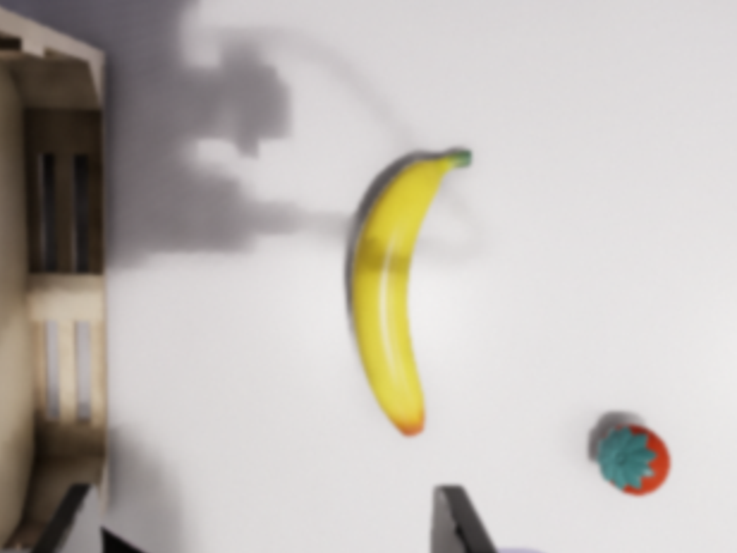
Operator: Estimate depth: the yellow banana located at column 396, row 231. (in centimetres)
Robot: Somewhere near 46 centimetres.
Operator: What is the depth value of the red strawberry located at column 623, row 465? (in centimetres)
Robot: 51 centimetres, roughly.
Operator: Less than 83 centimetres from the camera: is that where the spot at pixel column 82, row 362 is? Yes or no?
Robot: Yes
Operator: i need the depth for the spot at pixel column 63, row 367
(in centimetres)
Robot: Roughly 48 centimetres from the viewpoint.
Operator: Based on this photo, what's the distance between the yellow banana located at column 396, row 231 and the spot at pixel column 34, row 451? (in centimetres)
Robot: roughly 28 centimetres
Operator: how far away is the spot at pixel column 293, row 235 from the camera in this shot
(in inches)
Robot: Close to 19 inches.
